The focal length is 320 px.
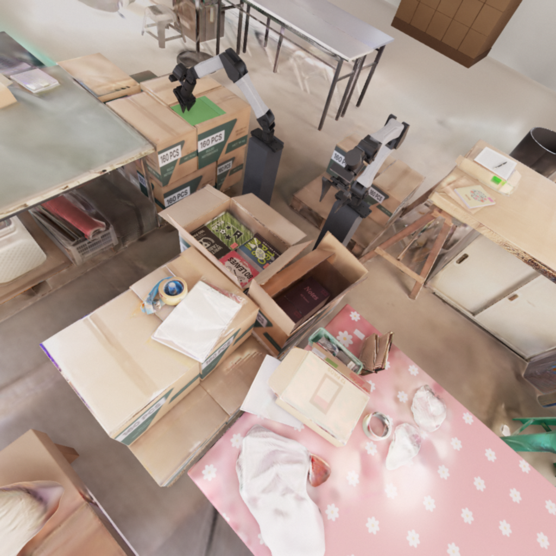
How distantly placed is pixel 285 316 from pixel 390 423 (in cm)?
52.7

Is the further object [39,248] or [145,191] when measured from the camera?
[145,191]

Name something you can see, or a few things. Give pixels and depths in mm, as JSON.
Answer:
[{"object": "closed carton", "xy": [116, 342], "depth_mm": 1183}, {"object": "small carton", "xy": [303, 370], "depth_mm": 1129}, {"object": "white plastic bag", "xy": [280, 469], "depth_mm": 995}, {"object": "cream notebook", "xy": [468, 197], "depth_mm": 1822}, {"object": "white flat packet", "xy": [210, 321], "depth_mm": 1266}, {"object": "crumpled clear wrapper", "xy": [404, 441], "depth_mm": 1146}]

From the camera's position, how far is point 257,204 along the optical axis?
1.734m

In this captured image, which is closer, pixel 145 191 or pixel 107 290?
pixel 107 290

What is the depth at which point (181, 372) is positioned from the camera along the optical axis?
3.840ft

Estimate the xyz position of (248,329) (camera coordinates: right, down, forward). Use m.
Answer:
(-0.137, 0.240, 1.498)

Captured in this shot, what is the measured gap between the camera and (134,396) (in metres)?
1.100

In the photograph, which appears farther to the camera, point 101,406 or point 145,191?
point 145,191

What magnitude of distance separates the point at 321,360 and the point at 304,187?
1.866m

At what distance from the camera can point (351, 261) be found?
1.496m

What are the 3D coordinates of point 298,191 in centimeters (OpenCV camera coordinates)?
(17.2, -71.3, 266.3)

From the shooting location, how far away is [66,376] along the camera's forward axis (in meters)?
1.094

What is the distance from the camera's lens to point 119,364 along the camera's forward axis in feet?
3.758

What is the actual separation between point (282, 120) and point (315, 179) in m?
1.058

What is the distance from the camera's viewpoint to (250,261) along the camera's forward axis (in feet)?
5.287

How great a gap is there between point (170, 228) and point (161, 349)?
1398 mm

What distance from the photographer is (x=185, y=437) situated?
4.376 ft
